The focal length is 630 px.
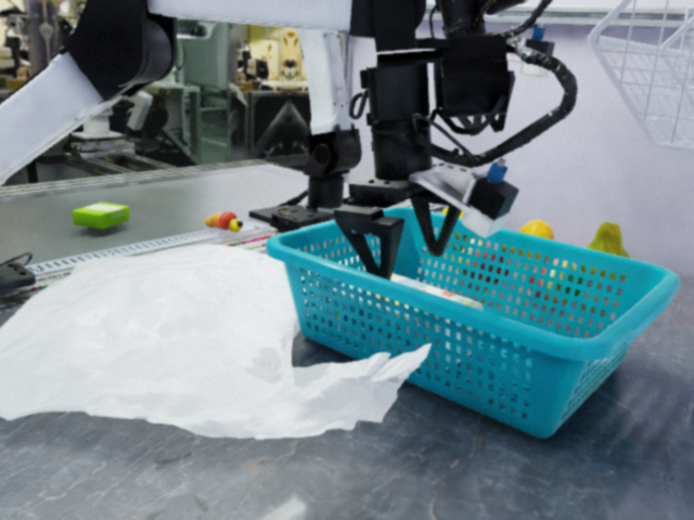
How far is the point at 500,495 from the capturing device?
0.45 metres

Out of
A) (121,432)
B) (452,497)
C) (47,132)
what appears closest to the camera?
(452,497)

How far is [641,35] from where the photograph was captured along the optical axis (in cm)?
100.6

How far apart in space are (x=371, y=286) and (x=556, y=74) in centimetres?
22.9

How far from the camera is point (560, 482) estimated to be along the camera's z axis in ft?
1.54

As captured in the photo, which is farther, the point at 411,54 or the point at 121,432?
the point at 411,54

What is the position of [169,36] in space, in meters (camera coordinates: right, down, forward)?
(-0.175, -0.221, 0.629)

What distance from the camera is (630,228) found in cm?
107.5

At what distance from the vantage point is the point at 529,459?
494 mm

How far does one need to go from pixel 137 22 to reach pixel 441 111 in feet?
0.94

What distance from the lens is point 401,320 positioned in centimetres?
56.4

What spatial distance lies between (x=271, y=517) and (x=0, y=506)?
0.577 feet

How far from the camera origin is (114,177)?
1394mm

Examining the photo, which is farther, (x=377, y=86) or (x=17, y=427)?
(x=377, y=86)

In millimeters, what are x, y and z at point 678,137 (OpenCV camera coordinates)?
(532, -197, 999)

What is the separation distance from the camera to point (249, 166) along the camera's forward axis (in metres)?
1.60

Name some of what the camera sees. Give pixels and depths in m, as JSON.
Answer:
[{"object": "teal plastic basket", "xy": [556, 366], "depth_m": 0.474}, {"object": "white crumpled sheet", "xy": [63, 346], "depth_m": 0.554}]

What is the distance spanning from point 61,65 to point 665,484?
0.62 meters
